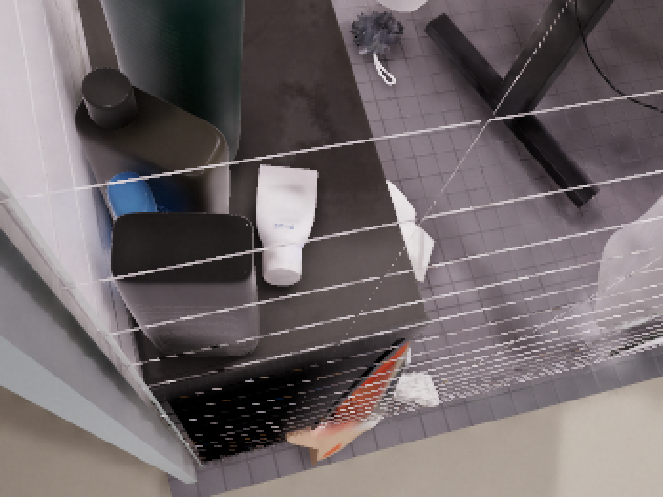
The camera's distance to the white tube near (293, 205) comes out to 53 centimetres.
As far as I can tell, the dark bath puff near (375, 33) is 165 centimetres from the camera.
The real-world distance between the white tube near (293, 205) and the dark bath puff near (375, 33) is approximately 121 centimetres.
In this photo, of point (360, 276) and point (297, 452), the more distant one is point (297, 452).
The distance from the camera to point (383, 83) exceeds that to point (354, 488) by 27 centimetres.
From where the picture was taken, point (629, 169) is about 172 centimetres away.
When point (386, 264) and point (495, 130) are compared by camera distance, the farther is point (495, 130).
